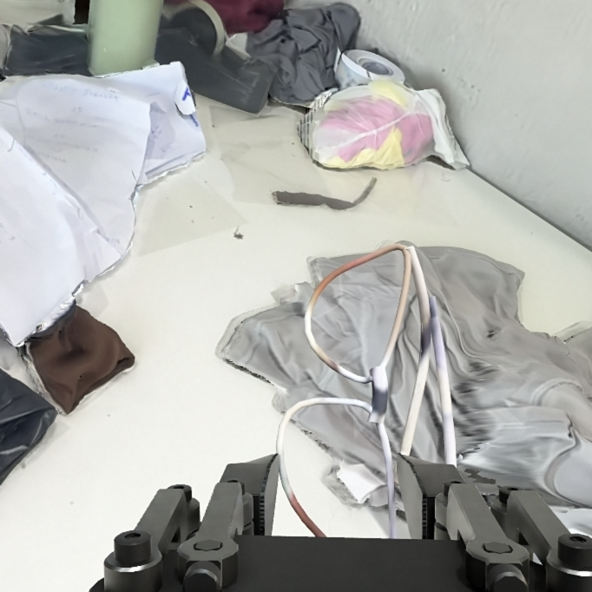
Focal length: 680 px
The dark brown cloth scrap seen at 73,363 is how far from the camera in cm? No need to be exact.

52

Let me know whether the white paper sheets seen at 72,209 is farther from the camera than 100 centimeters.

No.

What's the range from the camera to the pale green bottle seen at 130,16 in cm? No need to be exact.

74

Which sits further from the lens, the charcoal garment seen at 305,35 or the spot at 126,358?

charcoal garment seen at 305,35

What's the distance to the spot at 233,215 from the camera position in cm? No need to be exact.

75

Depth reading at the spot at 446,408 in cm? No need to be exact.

26

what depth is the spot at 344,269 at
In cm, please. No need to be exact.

26

